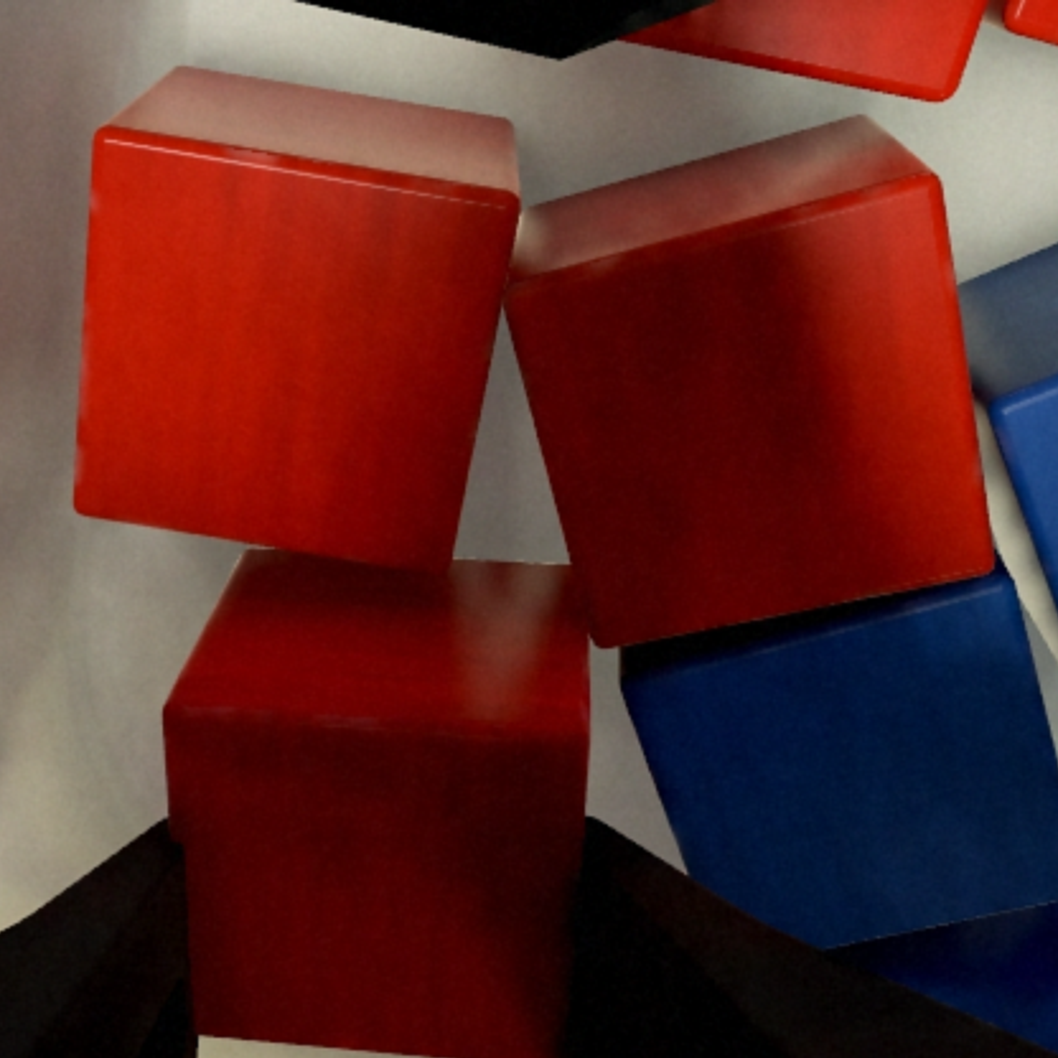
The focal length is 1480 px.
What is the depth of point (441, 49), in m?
0.132
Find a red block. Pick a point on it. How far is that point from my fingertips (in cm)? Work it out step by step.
Where the fingertips would meet: pixel (379, 879), depth ~ 12.8 cm
Red block: pixel (710, 314), depth ~ 10.8 cm
Forward = object depth - fingertip depth = 10.8 - 12.8 = -2.0 cm
Right of the fingertips ~ 2.4 cm
Down from the fingertips ~ -4.5 cm
Distance = sqrt(forward**2 + right**2 + down**2) = sqrt((-2.0)**2 + 2.4**2 + (-4.5)**2) = 5.5 cm
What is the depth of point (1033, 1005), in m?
0.129
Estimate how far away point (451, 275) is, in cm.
10.9
